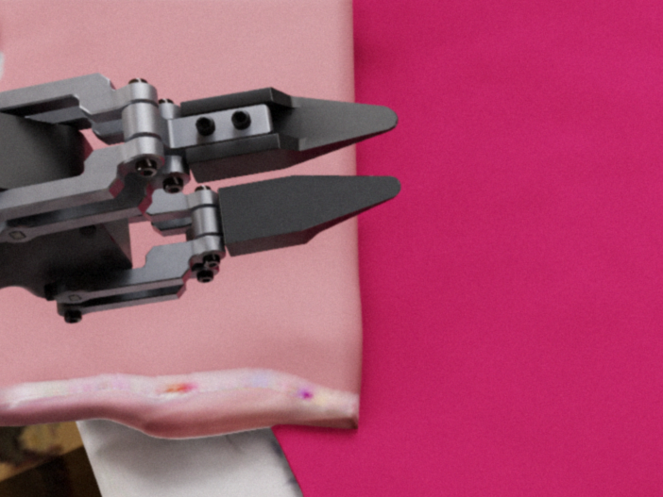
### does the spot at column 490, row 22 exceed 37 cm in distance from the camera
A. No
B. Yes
B.

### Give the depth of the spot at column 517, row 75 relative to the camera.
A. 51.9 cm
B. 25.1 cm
A.

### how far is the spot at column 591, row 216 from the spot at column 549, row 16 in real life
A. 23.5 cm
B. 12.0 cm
B.

